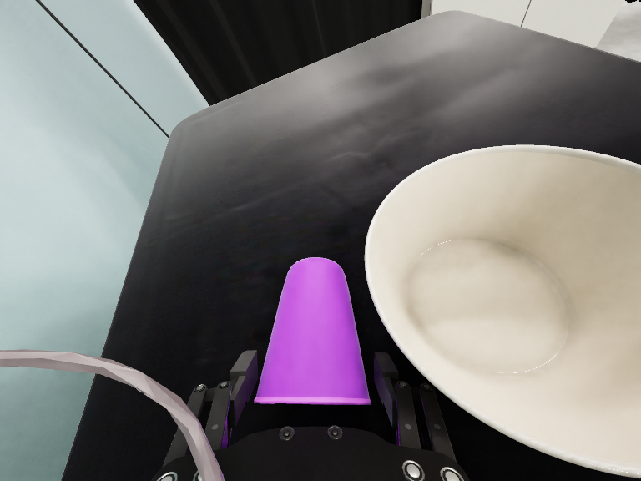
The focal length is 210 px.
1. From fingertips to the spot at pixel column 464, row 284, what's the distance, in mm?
~113 millimeters
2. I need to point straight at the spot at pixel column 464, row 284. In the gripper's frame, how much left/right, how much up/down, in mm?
Right by 102 millimeters, up by 46 millimeters
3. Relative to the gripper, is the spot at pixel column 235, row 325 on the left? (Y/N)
Y
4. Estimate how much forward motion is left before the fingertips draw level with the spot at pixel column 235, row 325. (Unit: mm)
~59 millimeters
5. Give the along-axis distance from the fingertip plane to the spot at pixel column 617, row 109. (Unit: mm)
~68 millimeters
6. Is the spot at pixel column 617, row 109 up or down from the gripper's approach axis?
Up
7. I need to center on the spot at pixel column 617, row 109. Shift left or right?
Right
